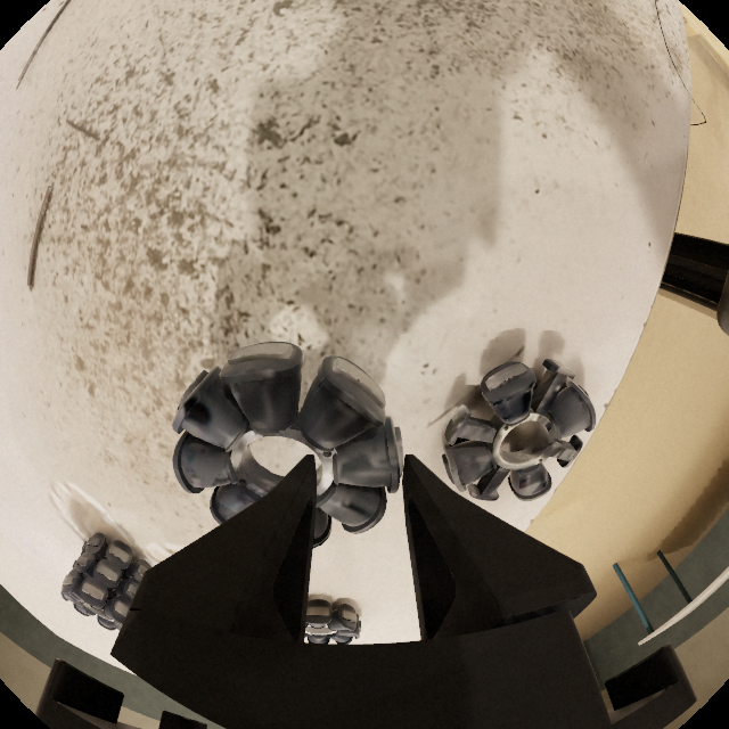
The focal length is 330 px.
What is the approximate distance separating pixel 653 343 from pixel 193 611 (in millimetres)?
1714

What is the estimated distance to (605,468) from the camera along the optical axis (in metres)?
1.404

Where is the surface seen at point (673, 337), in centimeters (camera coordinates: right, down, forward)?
(147.9, -12.8, 109.4)

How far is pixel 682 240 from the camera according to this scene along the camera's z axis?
31.0cm

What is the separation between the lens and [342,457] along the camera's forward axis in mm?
108

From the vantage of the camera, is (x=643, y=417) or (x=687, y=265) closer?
(x=687, y=265)

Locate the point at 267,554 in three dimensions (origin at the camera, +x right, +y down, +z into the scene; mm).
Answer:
(-18, 35, 52)

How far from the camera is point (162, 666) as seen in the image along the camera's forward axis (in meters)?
0.026

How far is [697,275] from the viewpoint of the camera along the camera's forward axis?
0.970 ft

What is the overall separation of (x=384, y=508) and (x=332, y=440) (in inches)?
1.52

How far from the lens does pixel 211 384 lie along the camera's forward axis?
9.9 cm

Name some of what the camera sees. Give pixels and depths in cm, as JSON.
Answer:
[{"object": "black roller assembly", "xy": [117, 609], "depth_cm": 17.0}]

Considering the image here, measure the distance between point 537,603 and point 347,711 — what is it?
0.031 m

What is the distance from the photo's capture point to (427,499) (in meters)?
0.078

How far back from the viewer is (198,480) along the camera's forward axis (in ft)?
0.358

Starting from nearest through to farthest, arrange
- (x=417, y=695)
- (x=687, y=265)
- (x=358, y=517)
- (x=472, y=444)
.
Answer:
1. (x=417, y=695)
2. (x=358, y=517)
3. (x=472, y=444)
4. (x=687, y=265)

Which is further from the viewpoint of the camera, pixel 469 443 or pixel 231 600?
pixel 469 443

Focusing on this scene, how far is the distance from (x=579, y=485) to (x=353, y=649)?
191.7 centimetres
